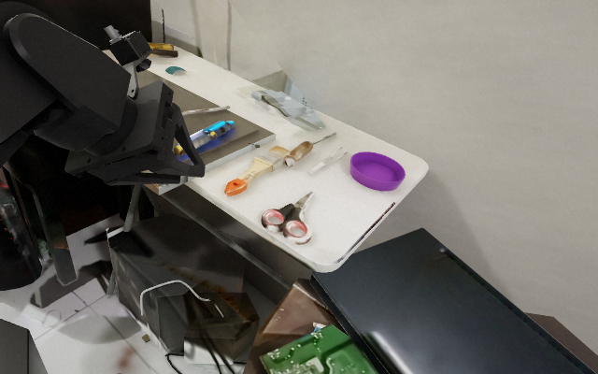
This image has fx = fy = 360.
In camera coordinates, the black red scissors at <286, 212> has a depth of 479 mm.
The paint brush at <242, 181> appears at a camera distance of 516 mm.
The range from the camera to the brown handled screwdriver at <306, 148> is 615 mm.
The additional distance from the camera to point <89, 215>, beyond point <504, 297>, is 815 mm.
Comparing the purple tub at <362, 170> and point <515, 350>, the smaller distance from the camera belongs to point <515, 350>.
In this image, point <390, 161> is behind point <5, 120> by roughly 435 mm.
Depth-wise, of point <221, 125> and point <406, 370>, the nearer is point <406, 370>.
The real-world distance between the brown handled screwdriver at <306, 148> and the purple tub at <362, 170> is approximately 104 mm.
